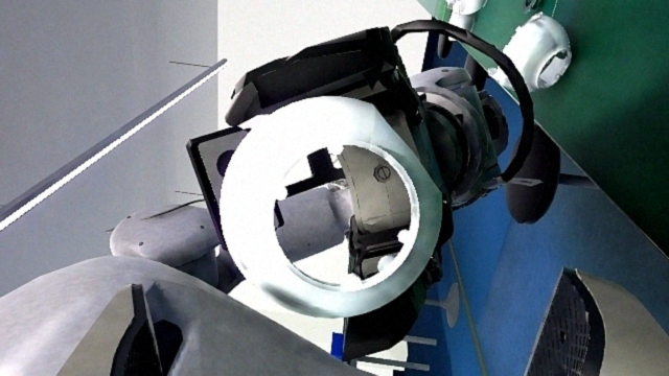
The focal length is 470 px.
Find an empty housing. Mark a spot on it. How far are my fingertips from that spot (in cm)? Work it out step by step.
Where the fingertips would meet: pixel (343, 283), depth ≈ 13.0 cm
Empty housing: pixel (356, 124), depth ≈ 13.8 cm
Ahead = object depth - fingertip depth = 13.8 - 13.0 = 0.8 cm
Right of the fingertips ≈ 0.4 cm
Down from the fingertips ≈ -4.5 cm
Total distance = √(ahead² + right² + down²) = √(0.8² + 0.4² + (-4.5)²) = 4.6 cm
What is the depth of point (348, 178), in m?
0.226
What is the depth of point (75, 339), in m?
0.281
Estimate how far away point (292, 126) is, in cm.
13.8
